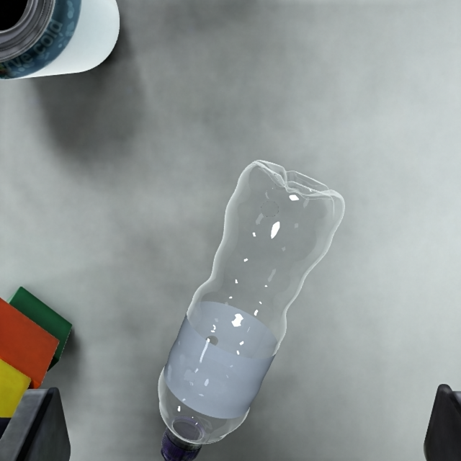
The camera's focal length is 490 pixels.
how much left or right till im lined up with the clear plastic bottle located at x=268, y=232
Report lengths in m. Number only. Use signs: + is right.
0.02
What two moves in the plane at right angles to the fingers would put the TCP in line with the spot at x=52, y=65? Report lengths in m. Number only. Use signs: + is right and down.
-0.07, -0.06
Please report the up or down distance, in the wrist camera image, between the gripper's pointing line and the spot at x=274, y=83. Report lengths in m. Number only. Count down as positive.
-0.04
what's the forward distance to the clear plastic bottle located at x=268, y=232 from the fingertips along the gripper's axis
Report lengths in m. Number only.
0.17
Tell me whether the spot at x=335, y=248 sits left of the fingers. Reply YES or NO.
NO.
